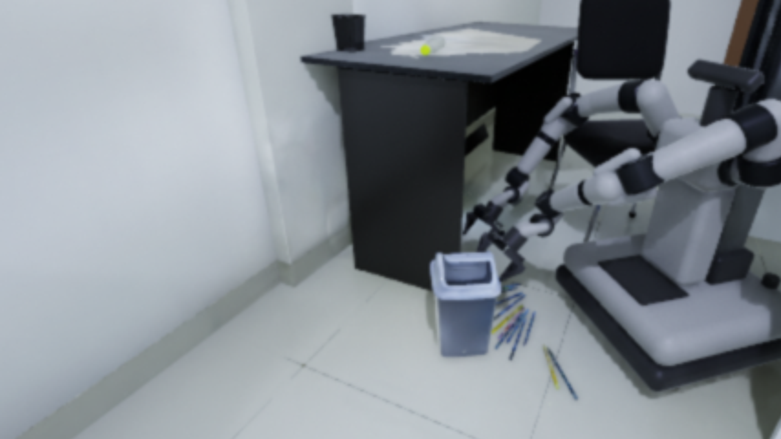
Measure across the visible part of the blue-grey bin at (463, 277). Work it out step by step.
Physical span: about 15.3 cm
Edge pixels: (435, 305), (495, 303)
Span in the image = sqrt((495 - 435)^2 + (305 - 303)^2) = 60 px
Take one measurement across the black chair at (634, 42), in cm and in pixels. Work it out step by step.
Physical span: about 32.9 cm
Edge pixels: (578, 37), (665, 46)
Span in the image = sqrt((665 - 578)^2 + (46 - 37)^2) = 87 px
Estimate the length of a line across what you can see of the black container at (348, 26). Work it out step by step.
Physical span: about 10.2 cm
Edge pixels: (348, 15), (348, 51)
Span in the image = 51 - 15 = 36 px
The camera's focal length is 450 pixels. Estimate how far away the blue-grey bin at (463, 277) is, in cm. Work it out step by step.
Depth = focal length * physical span / span in the image = 450 * 15.3 / 60 = 114.8 cm
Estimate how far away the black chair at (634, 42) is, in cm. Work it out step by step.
Depth = focal length * physical span / span in the image = 450 * 32.9 / 87 = 170.2 cm
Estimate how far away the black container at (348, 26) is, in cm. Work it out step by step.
Depth = focal length * physical span / span in the image = 450 * 10.2 / 36 = 127.5 cm
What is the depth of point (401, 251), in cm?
146.3
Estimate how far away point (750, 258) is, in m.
1.217
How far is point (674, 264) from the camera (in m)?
1.184
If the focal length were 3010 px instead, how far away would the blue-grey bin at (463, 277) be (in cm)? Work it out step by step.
Depth = focal length * physical span / span in the image = 3010 * 15.3 / 60 = 767.5 cm
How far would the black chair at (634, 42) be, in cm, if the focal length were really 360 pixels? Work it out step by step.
Depth = focal length * physical span / span in the image = 360 * 32.9 / 87 = 136.1 cm
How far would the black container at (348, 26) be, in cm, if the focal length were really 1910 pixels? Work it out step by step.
Depth = focal length * physical span / span in the image = 1910 * 10.2 / 36 = 541.2 cm
